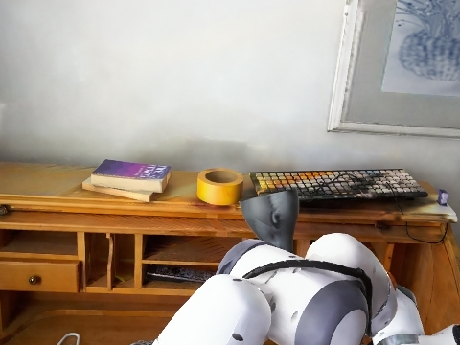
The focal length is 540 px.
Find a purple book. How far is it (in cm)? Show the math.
Pixel: (112, 171)
Endpoints: (92, 171), (169, 180)
Apparent size = sqrt((169 - 92)^2 + (180 - 171)^2) = 78 px
Physical size: about 18.1 cm
Depth = focal length * physical size / apparent size = 540 * 18.1 / 78 = 125.3 cm
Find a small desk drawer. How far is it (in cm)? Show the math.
Pixel: (34, 277)
Endpoints: (35, 291), (36, 258)
Apparent size = sqrt((36 - 35)^2 + (291 - 258)^2) = 33 px
Physical size: about 8.5 cm
Depth = focal length * physical size / apparent size = 540 * 8.5 / 33 = 139.1 cm
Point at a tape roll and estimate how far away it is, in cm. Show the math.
Pixel: (217, 193)
Endpoints: (197, 186), (243, 186)
Apparent size = 243 - 197 = 46 px
Physical size: about 10.8 cm
Depth = focal length * physical size / apparent size = 540 * 10.8 / 46 = 126.8 cm
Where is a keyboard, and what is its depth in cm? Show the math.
Pixel: (353, 190)
Endpoints: (256, 191), (425, 191)
Apparent size = 425 - 256 = 169 px
Physical size: about 43.1 cm
Depth = focal length * physical size / apparent size = 540 * 43.1 / 169 = 137.7 cm
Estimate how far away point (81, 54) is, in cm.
139.9
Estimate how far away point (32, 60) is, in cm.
139.7
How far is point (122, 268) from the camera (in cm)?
144.9
